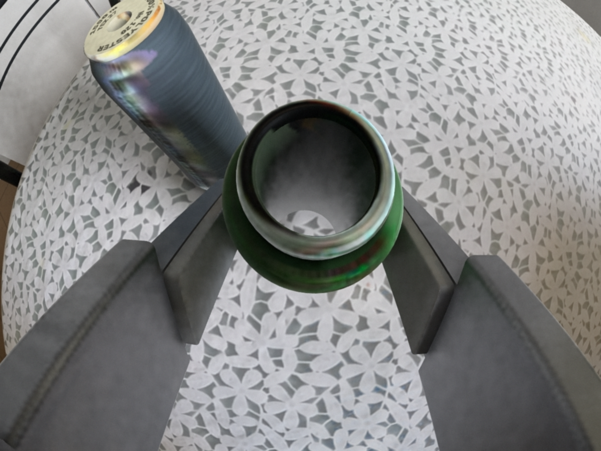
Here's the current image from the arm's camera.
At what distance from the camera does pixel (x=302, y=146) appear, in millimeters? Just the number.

58

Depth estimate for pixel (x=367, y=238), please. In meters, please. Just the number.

0.041

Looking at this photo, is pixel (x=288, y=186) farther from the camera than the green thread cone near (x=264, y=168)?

yes

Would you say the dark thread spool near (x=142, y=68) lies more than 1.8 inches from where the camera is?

yes

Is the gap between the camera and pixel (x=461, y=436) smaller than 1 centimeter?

no

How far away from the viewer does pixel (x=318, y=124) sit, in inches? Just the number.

1.9

